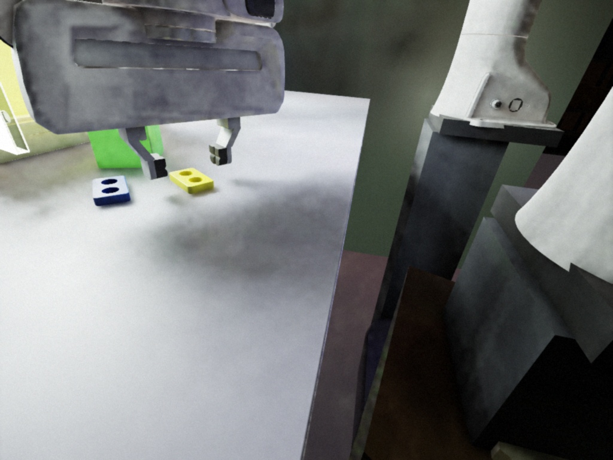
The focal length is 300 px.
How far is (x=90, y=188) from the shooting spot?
27.2 cm

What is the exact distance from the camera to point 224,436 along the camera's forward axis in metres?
0.109

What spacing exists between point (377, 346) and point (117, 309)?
0.723 metres

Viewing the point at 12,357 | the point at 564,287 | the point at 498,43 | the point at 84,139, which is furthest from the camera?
the point at 498,43

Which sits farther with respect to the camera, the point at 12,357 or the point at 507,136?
the point at 507,136

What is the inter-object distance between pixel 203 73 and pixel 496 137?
534 millimetres

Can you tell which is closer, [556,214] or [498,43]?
[556,214]

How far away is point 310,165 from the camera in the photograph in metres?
0.363

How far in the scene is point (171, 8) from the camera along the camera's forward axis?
7.47 inches

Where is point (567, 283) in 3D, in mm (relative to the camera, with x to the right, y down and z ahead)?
(152, 31, 173)

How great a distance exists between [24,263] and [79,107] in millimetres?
103

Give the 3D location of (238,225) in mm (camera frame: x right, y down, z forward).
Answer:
(-53, -4, 234)

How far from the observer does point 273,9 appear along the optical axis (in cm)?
24.2

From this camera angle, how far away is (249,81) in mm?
270

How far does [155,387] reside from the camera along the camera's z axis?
12.2 centimetres

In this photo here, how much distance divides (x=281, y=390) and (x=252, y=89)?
25.1 centimetres

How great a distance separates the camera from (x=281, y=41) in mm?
268
